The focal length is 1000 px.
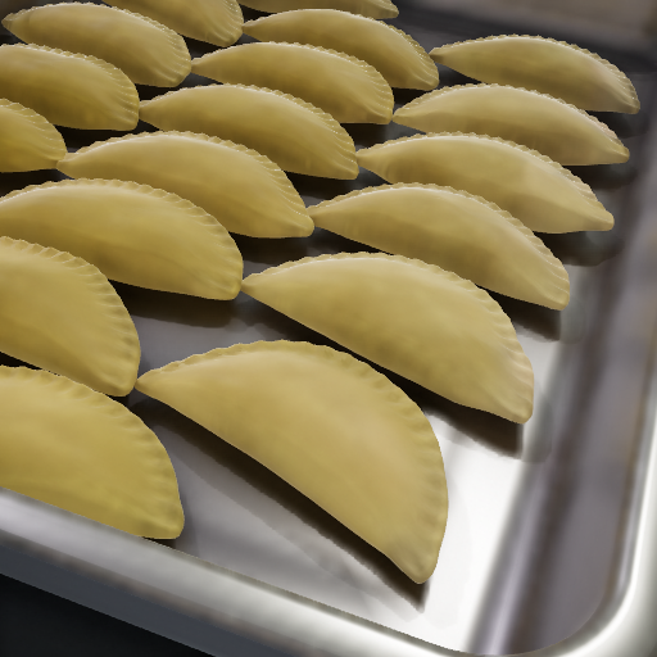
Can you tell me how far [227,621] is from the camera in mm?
148

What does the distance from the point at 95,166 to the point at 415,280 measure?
0.111 m

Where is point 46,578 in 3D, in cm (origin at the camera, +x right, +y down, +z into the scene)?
(-5.2, 4.6, 18.5)

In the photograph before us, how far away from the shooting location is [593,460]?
0.720 feet

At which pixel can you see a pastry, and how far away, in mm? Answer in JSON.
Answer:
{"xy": [438, 311], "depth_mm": 254}

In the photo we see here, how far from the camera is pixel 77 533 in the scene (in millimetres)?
158

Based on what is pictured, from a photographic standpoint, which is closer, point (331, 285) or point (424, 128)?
point (331, 285)

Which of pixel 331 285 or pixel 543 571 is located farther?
pixel 331 285

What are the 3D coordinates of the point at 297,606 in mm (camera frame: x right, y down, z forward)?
(-5, 42, 150)

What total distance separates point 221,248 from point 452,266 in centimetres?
6.7

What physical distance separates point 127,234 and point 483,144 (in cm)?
12.3

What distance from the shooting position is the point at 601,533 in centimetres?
18.2

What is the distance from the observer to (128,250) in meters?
0.270

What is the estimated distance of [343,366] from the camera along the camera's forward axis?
0.242 meters

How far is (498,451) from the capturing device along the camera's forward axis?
9.56 inches

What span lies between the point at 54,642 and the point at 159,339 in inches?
3.61

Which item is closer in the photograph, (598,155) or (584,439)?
(584,439)

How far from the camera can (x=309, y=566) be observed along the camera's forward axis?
210mm
